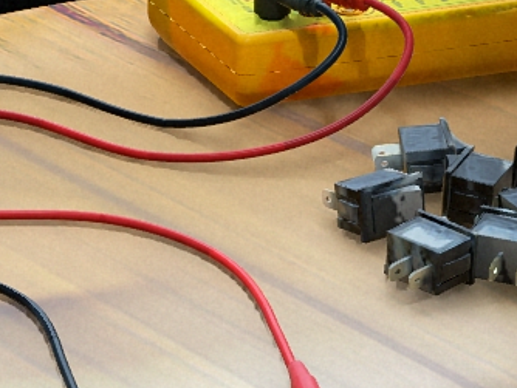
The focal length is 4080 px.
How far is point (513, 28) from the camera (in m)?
1.157
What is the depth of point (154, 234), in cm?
105.4
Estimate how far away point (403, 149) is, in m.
1.080
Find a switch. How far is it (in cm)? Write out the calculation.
Location: (426, 251)
Edge pixels: (387, 248), (476, 256)
Size in the image = √((476 - 387)² + (256 - 248)²) = 89 px
Physical size ≈ 2.3 cm
Distance from the camera = focal length · physical size / size in the image = 4080 · 2.3 / 89 = 105.4 cm
